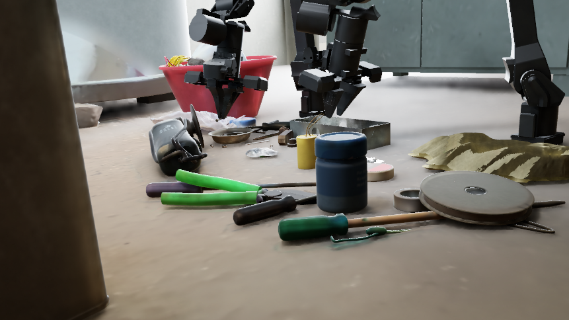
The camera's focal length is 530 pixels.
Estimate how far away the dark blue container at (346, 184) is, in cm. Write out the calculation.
Real span ≈ 6.5 cm
Opposite edges: (316, 186), (367, 184)
Span in pixels = √((367 - 316)² + (186 - 184)²) = 51 px
Distance from the camera = focal length · real span / span in pixels = 530 · 6.5 / 51 = 67.5 cm
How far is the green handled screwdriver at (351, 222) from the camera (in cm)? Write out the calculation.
Real span ≈ 19.4 cm
Opposite edges: (278, 230), (438, 214)
Span in pixels = √((438 - 278)² + (230 - 214)²) = 161 px
Distance from the camera = focal length · real span / span in pixels = 530 · 19.4 / 161 = 63.9 cm
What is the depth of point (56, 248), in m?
0.444
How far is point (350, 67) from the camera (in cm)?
101.4
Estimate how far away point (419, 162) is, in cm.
90.4
